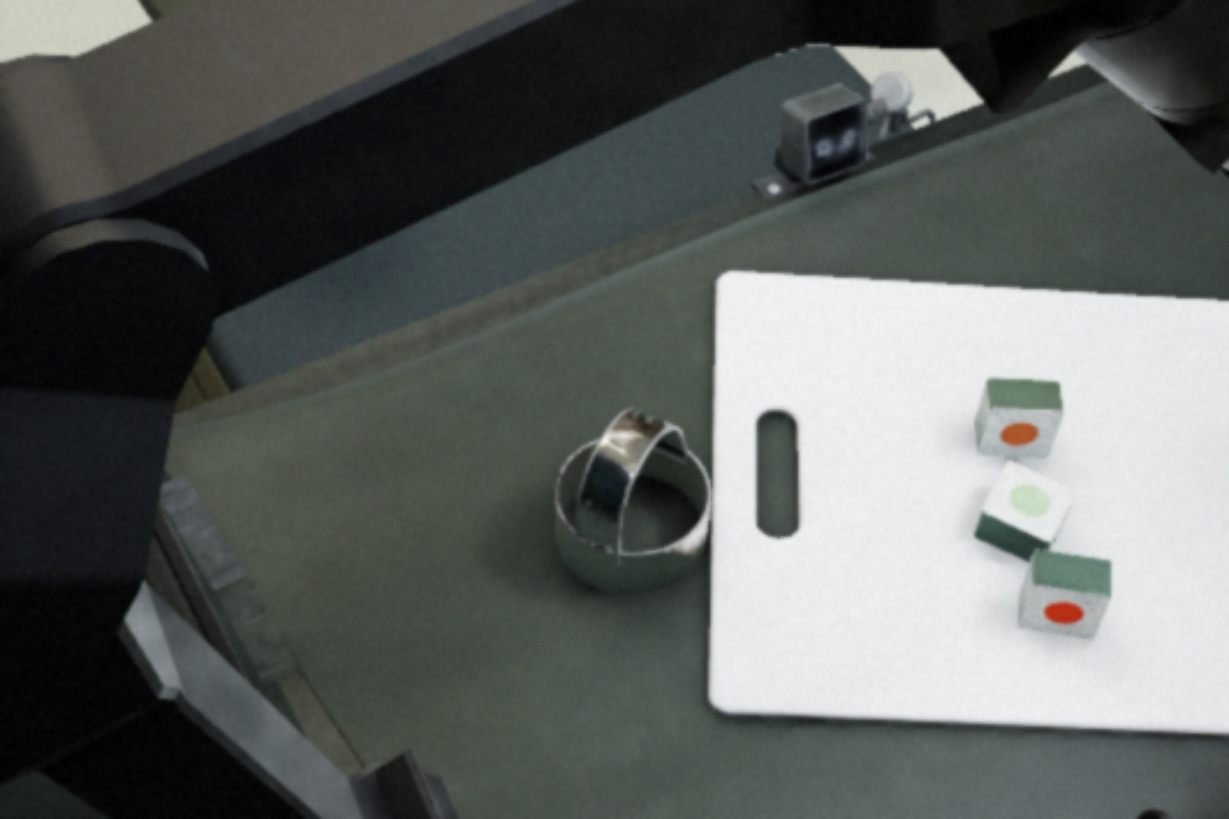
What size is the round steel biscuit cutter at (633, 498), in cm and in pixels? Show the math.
Actual size ≈ 8.9 cm
Opposite edges: (633, 407), (633, 594)
Size in the image = 594 − 407 = 187 px
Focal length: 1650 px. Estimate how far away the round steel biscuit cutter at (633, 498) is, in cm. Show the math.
Distance = focal length × actual size / size in the image = 1650 × 8.9 / 187 = 78.5 cm
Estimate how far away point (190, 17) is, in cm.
28.1
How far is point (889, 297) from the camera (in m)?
0.908
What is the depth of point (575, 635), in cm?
76.8
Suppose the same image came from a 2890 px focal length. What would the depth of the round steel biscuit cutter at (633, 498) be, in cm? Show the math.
Distance = focal length × actual size / size in the image = 2890 × 8.9 / 187 = 137.5 cm
